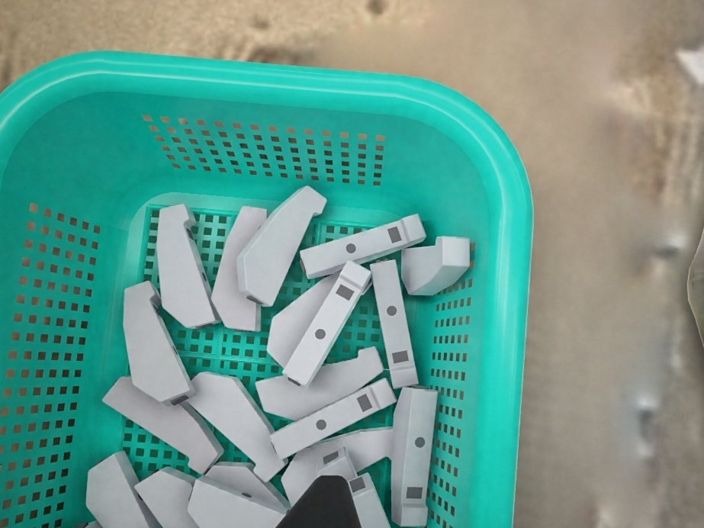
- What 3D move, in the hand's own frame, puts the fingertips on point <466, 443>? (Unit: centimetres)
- The fingertips will meet point <466, 443> after a gripper-frame move of 3.1 cm to the right, 3.8 cm down and 6.7 cm forward.
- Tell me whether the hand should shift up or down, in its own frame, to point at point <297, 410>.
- To aim directly at point <297, 410>, the end effector must shift, in its own frame, down.
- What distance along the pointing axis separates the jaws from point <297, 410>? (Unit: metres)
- Roughly 0.100 m ahead of the tips.
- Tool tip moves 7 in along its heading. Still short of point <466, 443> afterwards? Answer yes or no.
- No
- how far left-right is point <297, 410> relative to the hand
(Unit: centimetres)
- 2.1 cm to the left or so.
